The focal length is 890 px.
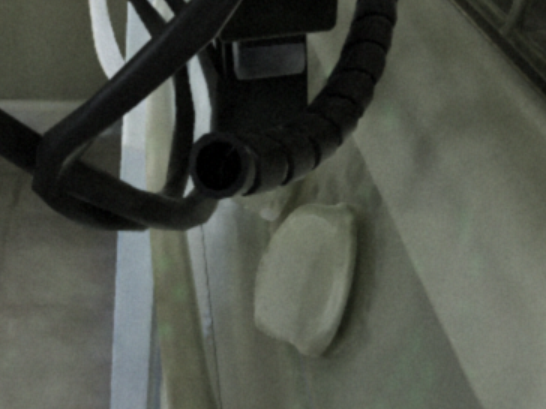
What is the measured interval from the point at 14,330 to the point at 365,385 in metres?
1.38

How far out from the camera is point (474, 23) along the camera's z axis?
1.190 ft

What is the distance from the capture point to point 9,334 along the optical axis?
1535 millimetres

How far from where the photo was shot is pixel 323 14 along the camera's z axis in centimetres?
19.8

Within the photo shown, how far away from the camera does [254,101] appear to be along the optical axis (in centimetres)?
23.7

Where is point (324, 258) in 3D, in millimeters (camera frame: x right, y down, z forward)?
(17, 17, 288)

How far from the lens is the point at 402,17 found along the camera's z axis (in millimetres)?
310

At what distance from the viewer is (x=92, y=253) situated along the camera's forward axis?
1774 millimetres

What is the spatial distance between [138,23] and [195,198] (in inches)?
33.00

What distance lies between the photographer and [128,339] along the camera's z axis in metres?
1.19

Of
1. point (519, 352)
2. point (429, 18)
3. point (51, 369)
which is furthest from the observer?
point (51, 369)

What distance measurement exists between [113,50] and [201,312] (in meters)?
0.45

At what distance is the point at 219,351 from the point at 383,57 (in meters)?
0.39

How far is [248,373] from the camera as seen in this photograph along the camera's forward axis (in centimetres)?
45.1

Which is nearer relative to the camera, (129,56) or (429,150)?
(429,150)

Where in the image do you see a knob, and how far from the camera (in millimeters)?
(315, 244), 289 millimeters

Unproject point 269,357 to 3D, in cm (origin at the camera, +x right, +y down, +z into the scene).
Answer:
(-0.2, 6.8, 39.5)

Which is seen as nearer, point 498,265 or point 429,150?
point 498,265
